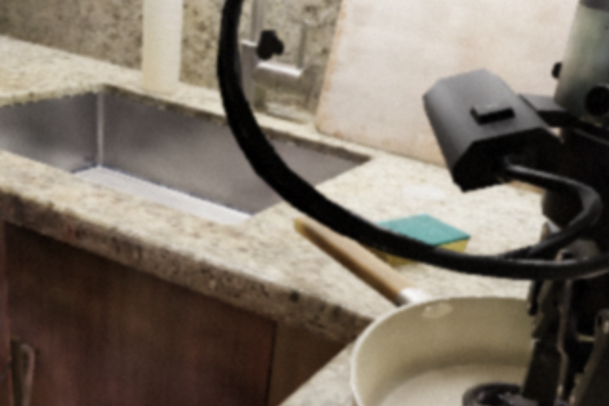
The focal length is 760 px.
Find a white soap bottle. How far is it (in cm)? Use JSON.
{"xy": [168, 12], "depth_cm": 120.6}
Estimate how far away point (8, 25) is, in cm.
150.2
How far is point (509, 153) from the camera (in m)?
0.30
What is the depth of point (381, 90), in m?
1.12
